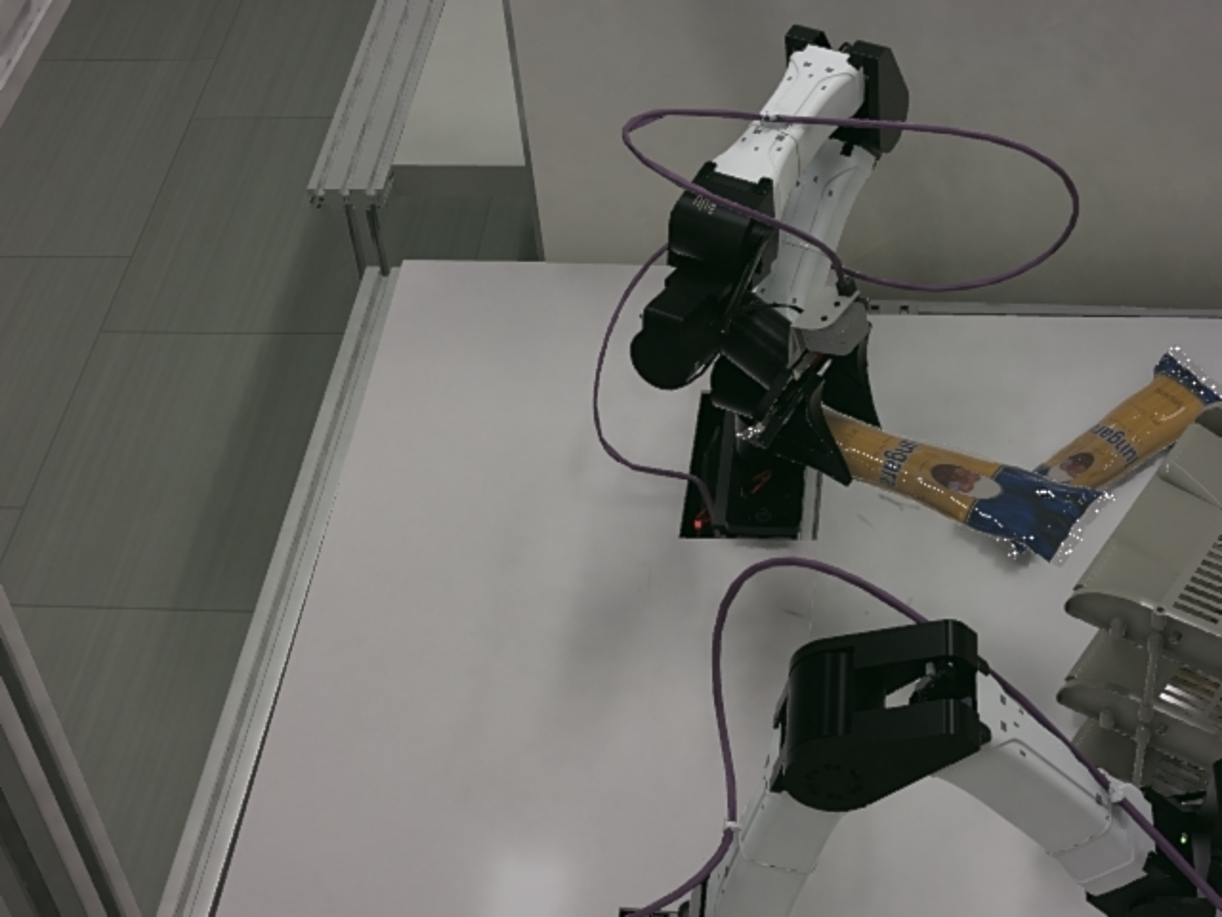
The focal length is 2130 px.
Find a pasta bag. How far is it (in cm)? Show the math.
Pixel: (1053, 533)
Endpoints: (842, 455), (1084, 530)
Size in pixels = sqrt((1084 - 842)^2 + (530 - 455)^2) = 253 px
Real size: about 21.0 cm
Depth = focal length * real size / size in pixels = 2130 * 21.0 / 253 = 176.8 cm
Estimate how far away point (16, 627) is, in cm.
89.4
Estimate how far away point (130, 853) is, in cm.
273.0
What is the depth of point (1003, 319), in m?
2.174
